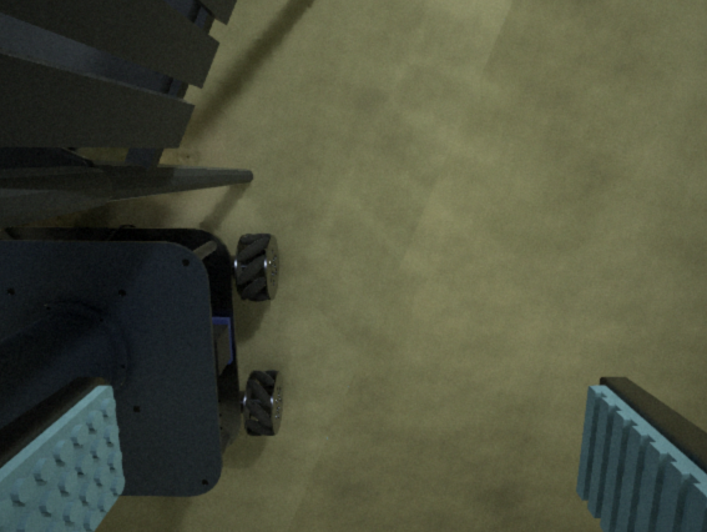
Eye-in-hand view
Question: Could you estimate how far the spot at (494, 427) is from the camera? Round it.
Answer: 112 centimetres.

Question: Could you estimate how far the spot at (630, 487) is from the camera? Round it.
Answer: 7 centimetres.

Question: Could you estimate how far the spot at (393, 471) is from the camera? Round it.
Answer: 115 centimetres.

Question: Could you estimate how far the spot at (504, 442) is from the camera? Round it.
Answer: 113 centimetres.

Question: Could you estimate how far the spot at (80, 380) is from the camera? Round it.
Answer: 8 centimetres.

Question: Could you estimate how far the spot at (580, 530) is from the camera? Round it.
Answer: 119 centimetres.

